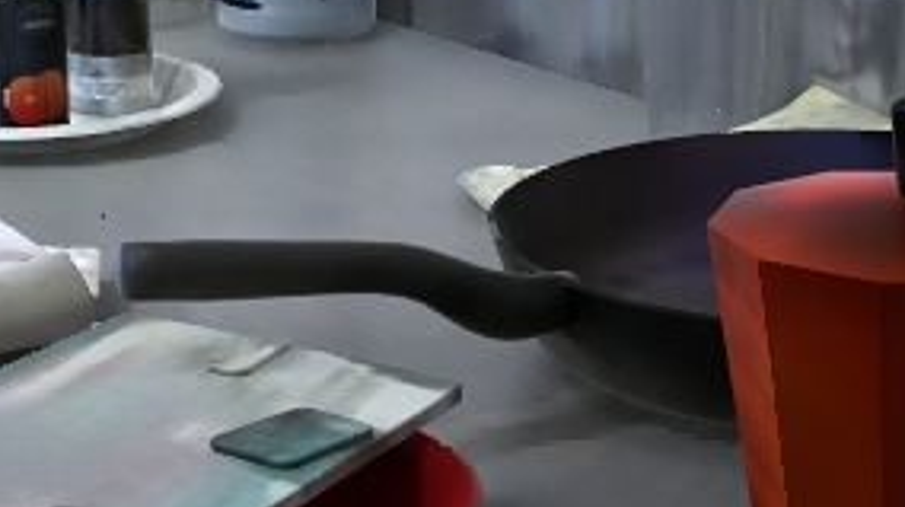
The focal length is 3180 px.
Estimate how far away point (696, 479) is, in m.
1.23
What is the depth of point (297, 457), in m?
1.09
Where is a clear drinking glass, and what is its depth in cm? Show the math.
Location: (683, 39)
Opposite edges: (641, 28), (763, 28)
Size in the image = 763 − 641 = 122 px
Actual size ≈ 6.6 cm
Distance from the camera = focal length × actual size / size in the image = 3180 × 6.6 / 122 = 172.0 cm
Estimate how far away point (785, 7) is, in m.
1.74
